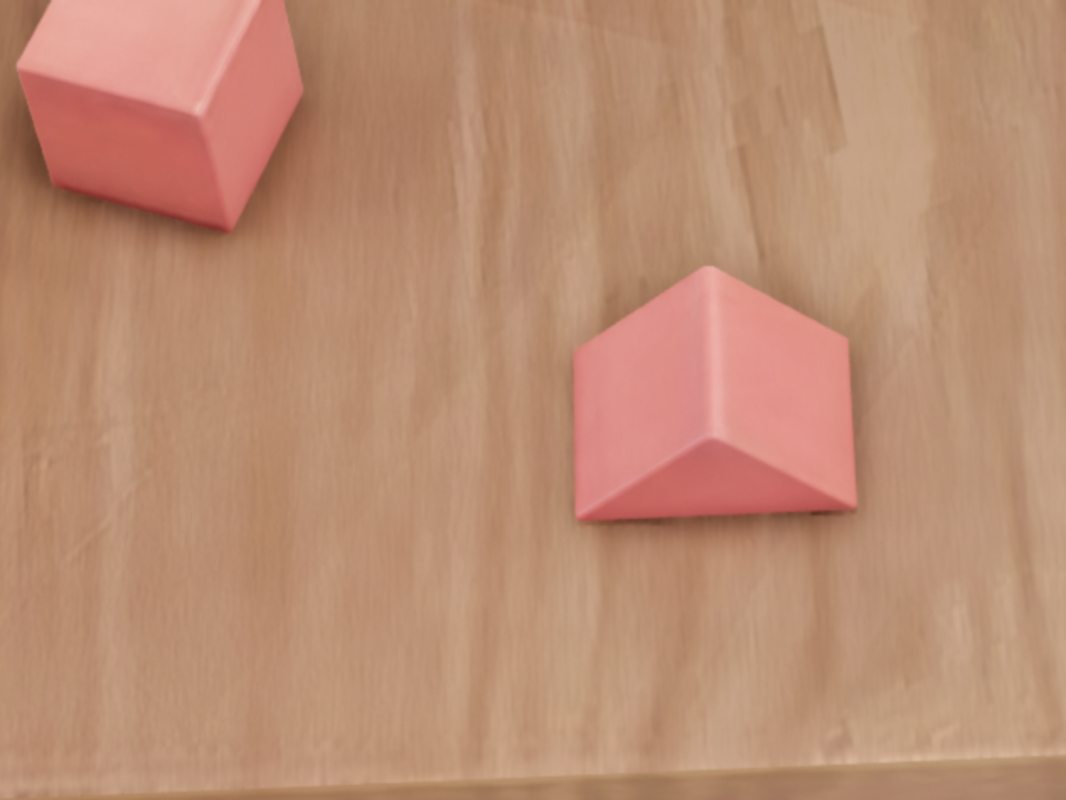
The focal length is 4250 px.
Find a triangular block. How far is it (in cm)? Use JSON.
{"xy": [662, 442], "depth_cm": 58.2}
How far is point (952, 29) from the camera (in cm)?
63.5
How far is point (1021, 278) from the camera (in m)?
0.608
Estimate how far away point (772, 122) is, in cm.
62.8
